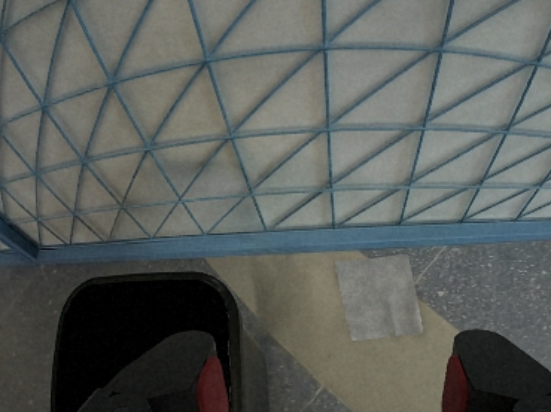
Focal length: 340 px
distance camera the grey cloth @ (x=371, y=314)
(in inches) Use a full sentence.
The estimated depth of the grey cloth @ (x=371, y=314) from the camera is 19.1 inches.
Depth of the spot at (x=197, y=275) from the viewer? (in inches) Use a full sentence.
From where the picture was taken, the spot at (x=197, y=275) is about 12.4 inches away.
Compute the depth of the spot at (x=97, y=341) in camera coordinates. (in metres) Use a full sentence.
From the viewpoint of this photo, the spot at (x=97, y=341) is 0.360 metres away.
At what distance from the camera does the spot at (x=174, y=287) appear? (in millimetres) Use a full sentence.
The range from the camera to the spot at (x=174, y=287) is 332 millimetres.
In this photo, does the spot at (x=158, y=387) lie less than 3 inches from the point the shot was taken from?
No.
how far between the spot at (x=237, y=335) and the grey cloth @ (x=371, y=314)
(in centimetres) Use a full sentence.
distance from the spot at (x=237, y=335) to the grey cloth @ (x=371, y=314) is roughly 28.3 centimetres
